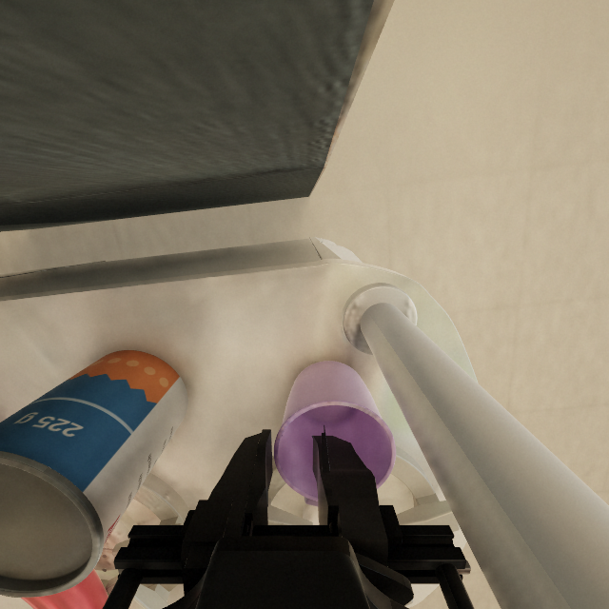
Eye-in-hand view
Input: distance from camera to point (x=370, y=457)? Measure in m. Roughly is fine.
Output: 0.13 metres
Input: I'm checking: point (x=583, y=490) further than 0.09 metres from the camera?
Output: no
Input: Point (x=328, y=456) and point (x=348, y=512): which of them is farther from the lens?
Output: point (x=328, y=456)
Input: what is distance of point (x=247, y=96) to the camera
Measure in m. Roughly is fine.
Output: 0.06 metres
Input: What's the distance to point (x=58, y=594) from the camera position? Measure in m. Roughly is fine.
Output: 0.16 metres
Input: Say how far point (x=247, y=96) is from point (x=370, y=457). Measure in m. Roughly is fine.
Output: 0.15 metres
Input: Estimate the distance from the camera to point (x=357, y=514). Measure in m. Roughly is fine.
Output: 0.08 metres
Input: Based on this photo, what's the distance between point (x=58, y=594) and point (x=357, y=514)? Measure in m. Roughly is fine.
Output: 0.20 metres
